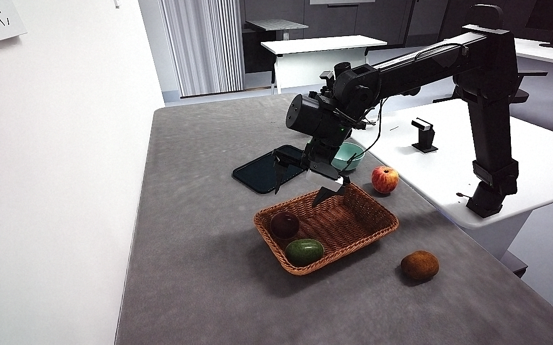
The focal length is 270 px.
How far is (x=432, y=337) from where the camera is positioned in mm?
471

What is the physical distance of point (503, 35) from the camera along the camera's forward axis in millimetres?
423

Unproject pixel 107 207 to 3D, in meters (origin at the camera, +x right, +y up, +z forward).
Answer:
(-0.349, -0.073, 0.561)

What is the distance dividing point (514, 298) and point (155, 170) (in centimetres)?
99.1

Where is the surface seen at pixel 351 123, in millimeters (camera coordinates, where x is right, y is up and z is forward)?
(137, 90, 500)

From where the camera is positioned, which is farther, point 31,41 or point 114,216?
point 114,216

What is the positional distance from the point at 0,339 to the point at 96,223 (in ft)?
0.861

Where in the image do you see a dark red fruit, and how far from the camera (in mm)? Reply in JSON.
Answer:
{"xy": [284, 228], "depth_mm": 605}

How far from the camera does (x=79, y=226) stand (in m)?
0.437

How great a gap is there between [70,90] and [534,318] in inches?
36.98

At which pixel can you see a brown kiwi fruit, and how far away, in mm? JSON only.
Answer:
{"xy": [422, 262], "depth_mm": 543}

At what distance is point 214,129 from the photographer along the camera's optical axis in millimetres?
1184

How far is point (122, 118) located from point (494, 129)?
0.927 m

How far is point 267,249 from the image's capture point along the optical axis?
637mm

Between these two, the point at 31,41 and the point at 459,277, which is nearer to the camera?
the point at 31,41

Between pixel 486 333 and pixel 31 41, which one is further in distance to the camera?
pixel 486 333

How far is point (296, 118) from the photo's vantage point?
458 mm

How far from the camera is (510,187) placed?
2.063 feet

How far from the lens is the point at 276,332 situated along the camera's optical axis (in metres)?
0.482
